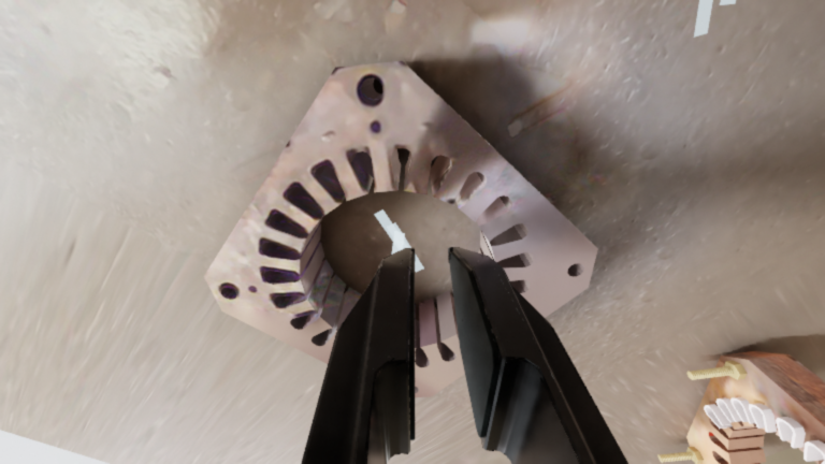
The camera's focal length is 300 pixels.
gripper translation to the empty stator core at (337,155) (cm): left: 3; up: 3; forward: 2
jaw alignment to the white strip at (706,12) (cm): right: 10; up: 7
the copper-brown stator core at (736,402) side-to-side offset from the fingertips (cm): right: 20
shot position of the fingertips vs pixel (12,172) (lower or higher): lower
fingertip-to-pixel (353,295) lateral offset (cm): left: 4
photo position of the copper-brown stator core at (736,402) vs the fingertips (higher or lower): lower
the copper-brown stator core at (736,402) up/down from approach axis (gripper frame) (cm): down: 13
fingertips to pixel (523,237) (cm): 4
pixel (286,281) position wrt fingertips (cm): left: 6; down: 3; forward: 2
